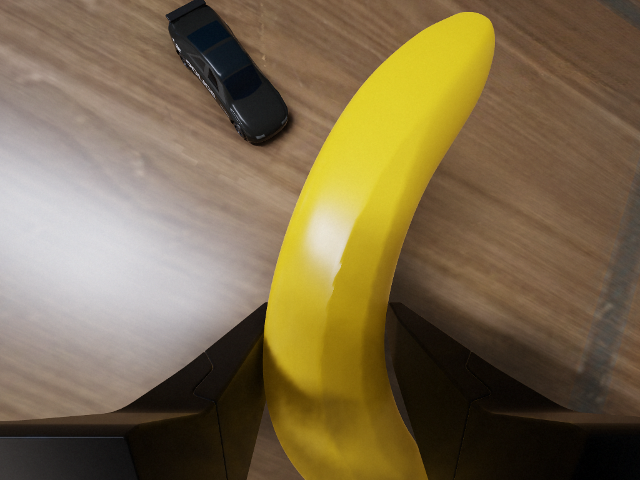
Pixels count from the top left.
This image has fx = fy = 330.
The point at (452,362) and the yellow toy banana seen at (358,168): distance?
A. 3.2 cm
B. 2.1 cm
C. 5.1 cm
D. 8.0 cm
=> C.
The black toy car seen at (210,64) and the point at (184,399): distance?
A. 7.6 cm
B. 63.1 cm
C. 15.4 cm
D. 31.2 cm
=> C.
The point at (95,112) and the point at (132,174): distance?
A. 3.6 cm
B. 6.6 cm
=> A.
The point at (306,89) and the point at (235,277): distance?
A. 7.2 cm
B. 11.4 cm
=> B.
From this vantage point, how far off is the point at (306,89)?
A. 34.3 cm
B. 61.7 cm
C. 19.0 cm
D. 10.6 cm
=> C.
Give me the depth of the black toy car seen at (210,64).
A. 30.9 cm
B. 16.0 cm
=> B.
